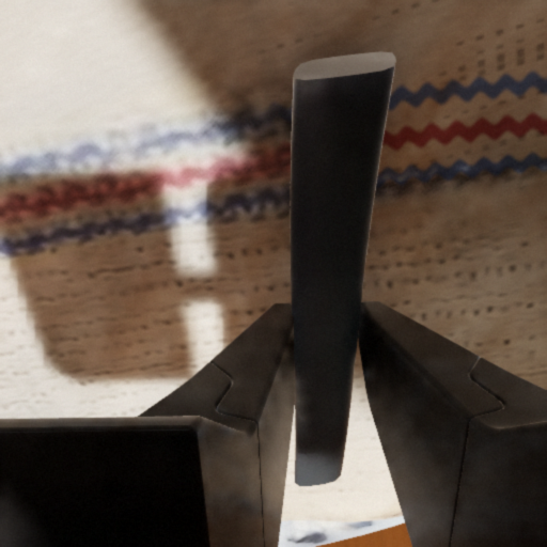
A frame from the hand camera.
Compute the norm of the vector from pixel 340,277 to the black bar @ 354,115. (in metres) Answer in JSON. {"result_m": 0.030}
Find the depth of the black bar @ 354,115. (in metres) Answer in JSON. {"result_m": 0.074}
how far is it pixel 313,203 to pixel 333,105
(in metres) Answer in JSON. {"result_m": 0.016}
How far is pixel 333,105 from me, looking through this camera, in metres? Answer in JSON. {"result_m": 0.073}
